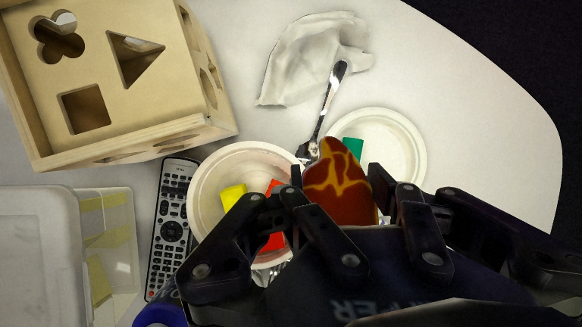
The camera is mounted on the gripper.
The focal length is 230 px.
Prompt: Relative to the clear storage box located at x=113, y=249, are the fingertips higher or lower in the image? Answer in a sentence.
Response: In the image, the fingertips appear higher than the clear storage box located at x=113, y=249.

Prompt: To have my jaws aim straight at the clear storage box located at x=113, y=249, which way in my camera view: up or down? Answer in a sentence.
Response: To line up on the clear storage box located at x=113, y=249, the camera view shows the gripper should go down.

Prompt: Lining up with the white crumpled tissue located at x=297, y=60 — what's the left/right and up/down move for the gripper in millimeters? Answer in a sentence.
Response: To face the white crumpled tissue located at x=297, y=60 head-on, the hand should translate 21 mm to the left and 81 mm up.

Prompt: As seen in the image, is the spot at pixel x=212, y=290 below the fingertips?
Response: Yes.

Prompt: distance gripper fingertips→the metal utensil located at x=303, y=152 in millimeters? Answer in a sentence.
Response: The straight-line distance between the gripper tips and the metal utensil located at x=303, y=152 is 157 mm.

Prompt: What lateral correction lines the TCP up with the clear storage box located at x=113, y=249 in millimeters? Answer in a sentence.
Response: Relative to the jaws, the side-to-side position of the clear storage box located at x=113, y=249 is 241 mm to the left.

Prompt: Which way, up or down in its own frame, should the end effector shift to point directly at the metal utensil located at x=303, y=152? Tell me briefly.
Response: Go down.

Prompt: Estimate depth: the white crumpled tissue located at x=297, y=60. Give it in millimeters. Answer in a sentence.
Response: The distance between the lens and the white crumpled tissue located at x=297, y=60 is 301 mm.

